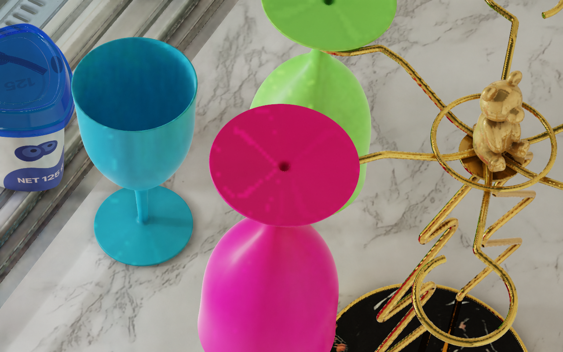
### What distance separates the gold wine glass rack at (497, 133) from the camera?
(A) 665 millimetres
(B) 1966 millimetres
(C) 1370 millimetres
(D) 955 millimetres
(A) 665 millimetres

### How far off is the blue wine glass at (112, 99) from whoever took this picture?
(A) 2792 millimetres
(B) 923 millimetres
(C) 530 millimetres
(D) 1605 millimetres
(B) 923 millimetres

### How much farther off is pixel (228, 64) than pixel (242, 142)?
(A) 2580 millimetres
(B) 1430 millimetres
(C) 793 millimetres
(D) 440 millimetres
(D) 440 millimetres

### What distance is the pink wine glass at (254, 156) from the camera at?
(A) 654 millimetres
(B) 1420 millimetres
(A) 654 millimetres

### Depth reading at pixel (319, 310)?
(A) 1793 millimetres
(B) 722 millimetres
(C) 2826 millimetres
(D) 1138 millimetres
(B) 722 millimetres

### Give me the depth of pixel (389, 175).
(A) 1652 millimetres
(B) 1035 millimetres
(B) 1035 millimetres

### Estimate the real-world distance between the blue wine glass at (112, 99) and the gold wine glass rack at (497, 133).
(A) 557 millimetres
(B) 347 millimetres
(B) 347 millimetres

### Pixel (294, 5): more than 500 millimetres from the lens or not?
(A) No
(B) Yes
(B) Yes

